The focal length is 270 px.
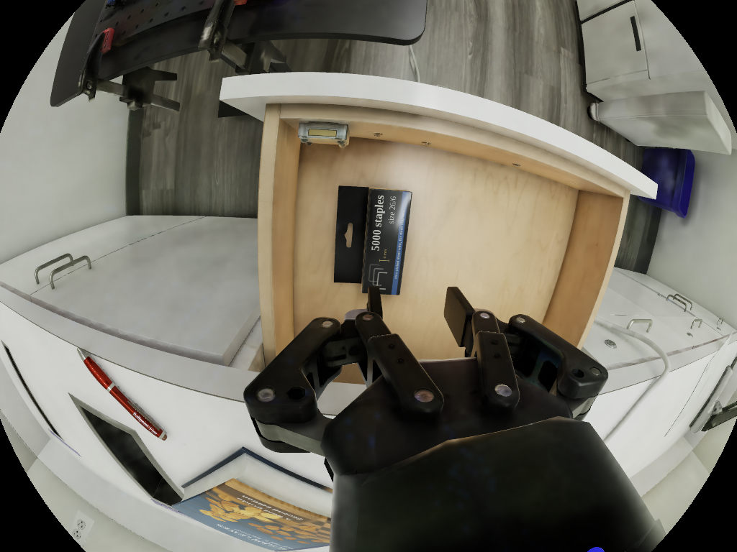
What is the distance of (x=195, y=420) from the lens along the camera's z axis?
0.624 feet

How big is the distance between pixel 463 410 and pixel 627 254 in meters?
1.795

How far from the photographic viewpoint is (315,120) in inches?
7.24

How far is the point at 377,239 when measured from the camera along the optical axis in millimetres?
266

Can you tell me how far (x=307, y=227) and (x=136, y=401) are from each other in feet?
0.889

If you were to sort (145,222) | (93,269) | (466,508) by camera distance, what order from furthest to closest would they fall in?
(145,222), (93,269), (466,508)

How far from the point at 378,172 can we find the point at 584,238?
0.273 metres

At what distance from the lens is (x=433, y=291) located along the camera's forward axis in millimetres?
322

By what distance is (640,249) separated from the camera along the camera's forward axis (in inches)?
41.61

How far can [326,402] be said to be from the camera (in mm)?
195

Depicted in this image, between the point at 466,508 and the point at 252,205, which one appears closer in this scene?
the point at 466,508

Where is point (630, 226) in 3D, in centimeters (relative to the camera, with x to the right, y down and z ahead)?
(147.4, -28.2, 101.2)

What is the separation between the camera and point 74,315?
0.208 meters

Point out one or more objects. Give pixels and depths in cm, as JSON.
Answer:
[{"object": "black box", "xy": [381, 264], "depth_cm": 27.6}, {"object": "red pen", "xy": [148, 426], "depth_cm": 18.5}, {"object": "blue book", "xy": [237, 497], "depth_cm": 17.4}, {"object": "drawer", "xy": [671, 323], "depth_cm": 39.3}]

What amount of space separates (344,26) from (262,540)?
0.630 m

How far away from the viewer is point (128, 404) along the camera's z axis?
0.585 feet

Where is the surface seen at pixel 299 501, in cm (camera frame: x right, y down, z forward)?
(-6.6, 21.8, 19.4)

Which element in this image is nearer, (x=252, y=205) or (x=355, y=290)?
(x=355, y=290)
